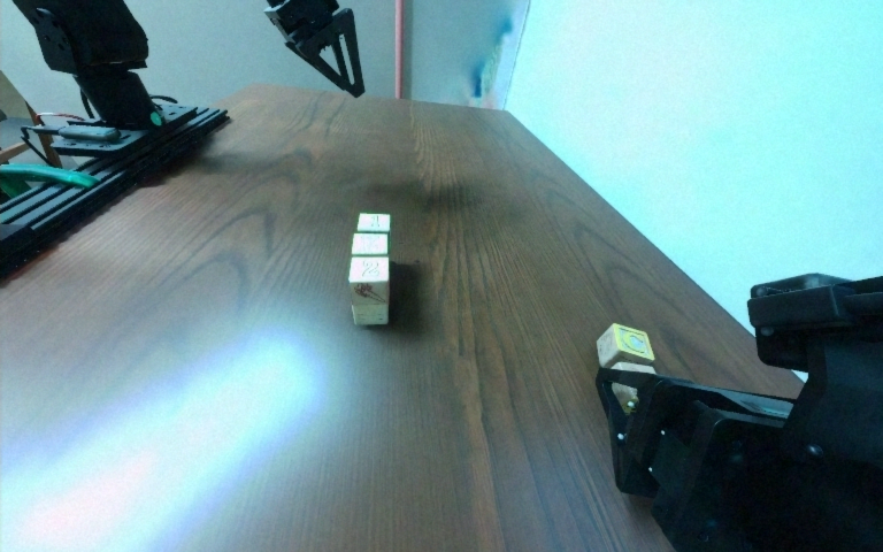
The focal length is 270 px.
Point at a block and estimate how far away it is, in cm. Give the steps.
Pixel: (376, 250)
Edge pixels: (353, 245), (387, 245)
Apparent span = 387 - 353 = 34 px
Actual span ~ 2.9 cm
Distance from the camera = focal length * actual span / apparent span = 270 * 2.9 / 34 = 23.0 cm
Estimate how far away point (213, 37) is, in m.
0.88
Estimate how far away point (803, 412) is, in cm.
10.4
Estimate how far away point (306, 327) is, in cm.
24.1
